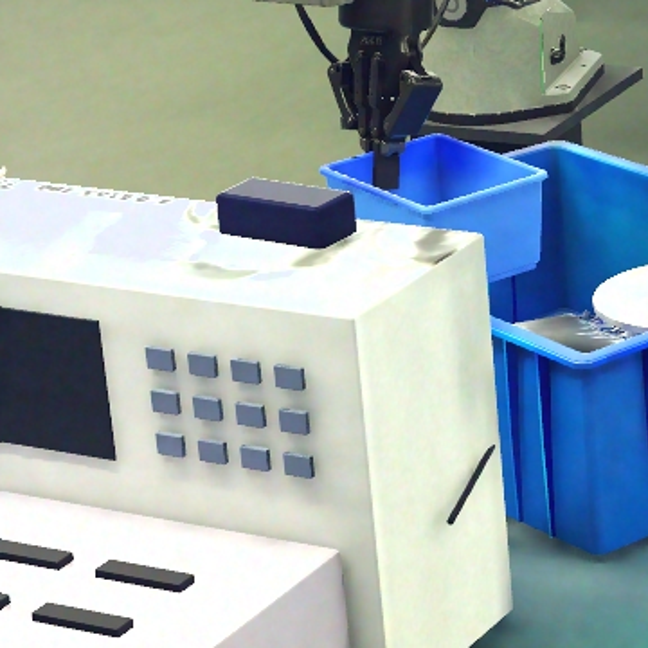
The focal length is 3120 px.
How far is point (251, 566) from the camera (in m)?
2.10
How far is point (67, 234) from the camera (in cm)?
223.9
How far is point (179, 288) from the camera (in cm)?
211.7
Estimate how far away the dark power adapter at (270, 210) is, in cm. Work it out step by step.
True size: about 10.2 cm
Edge pixels: (216, 202), (356, 224)
Apparent size = sqrt((356 - 216)^2 + (224 - 202)^2) = 142 px
Distance = focal length * true size / apparent size = 3120 * 10.2 / 142 = 224.1 cm
